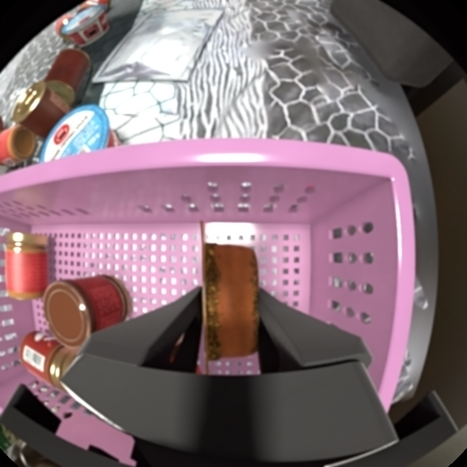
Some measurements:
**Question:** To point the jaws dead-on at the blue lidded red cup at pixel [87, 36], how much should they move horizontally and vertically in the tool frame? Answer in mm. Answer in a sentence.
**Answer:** Getting the TCP in line with the blue lidded red cup at pixel [87, 36] takes 231 millimetres to the left and 304 millimetres up.

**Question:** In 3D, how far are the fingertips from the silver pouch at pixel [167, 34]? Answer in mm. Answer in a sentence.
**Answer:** The silver pouch at pixel [167, 34] lies roughly 295 millimetres from the fingertips.

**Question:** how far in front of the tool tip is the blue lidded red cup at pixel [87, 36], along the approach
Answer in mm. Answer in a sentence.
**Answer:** The along-axis distance from the fingertips to the blue lidded red cup at pixel [87, 36] works out to 184 millimetres.

